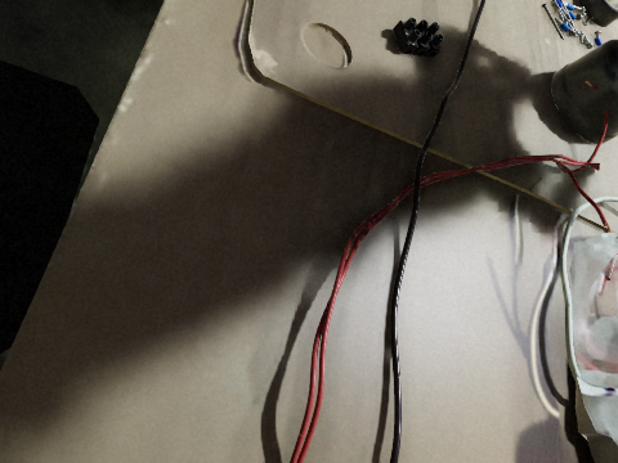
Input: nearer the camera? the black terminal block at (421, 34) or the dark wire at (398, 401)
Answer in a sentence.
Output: Of the black terminal block at (421, 34) and the dark wire at (398, 401), the one in front from the camera's view is the dark wire.
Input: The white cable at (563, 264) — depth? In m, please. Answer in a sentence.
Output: From where the picture was taken, the white cable at (563, 264) is about 0.353m away.
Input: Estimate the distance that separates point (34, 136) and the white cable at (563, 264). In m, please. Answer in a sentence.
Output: The white cable at (563, 264) lies at a distance from point (34, 136) of about 1.059m.
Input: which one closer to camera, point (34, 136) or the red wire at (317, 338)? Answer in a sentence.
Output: Comparing point (34, 136) with the red wire at (317, 338), the nearer to the camera is the red wire at (317, 338).
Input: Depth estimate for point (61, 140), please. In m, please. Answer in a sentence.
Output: Measured from the camera, point (61, 140) is 1.118m away.
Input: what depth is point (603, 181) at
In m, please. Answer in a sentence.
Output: Measured from the camera, point (603, 181) is 0.426m away.
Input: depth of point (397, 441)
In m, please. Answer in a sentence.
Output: The estimated depth of point (397, 441) from the camera is 0.243m.
